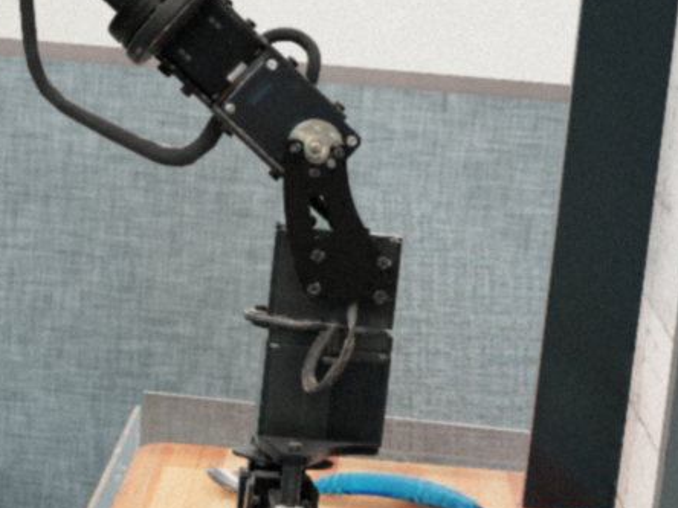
### Depth to the spoon at 332,484, please. I need it in centimeters. Tell me briefly.
85.8cm or so.

### what depth is the surface at 442,394 at
I need it in centimeters. Answer in a sentence.
I'd estimate 97.5cm.

### If you measured straight from the surface at 442,394 to the spoon at 332,484 with a ruler, what would you get in centimeters? Tell me briefly.
13.8cm or so.

### Estimate how far from the lens the surface at 96,229 is. I need it in centimeters. Answer in a sentence.
I'd say 96.0cm.

### Which is at a greater distance from the camera, the surface at 31,70 or the surface at 558,315? Answer in a sentence.
The surface at 558,315 is farther.

### I need to know: is the surface at 150,14 nearer the camera than the surface at 515,147 is? (yes/no)
Yes

### More than 110cm between the camera and the surface at 593,26? (yes/no)
No

### What's the spatial distance between the surface at 150,14 and the surface at 96,229 in centimeters? Answer in a sentence.
It comes to 35.9cm.

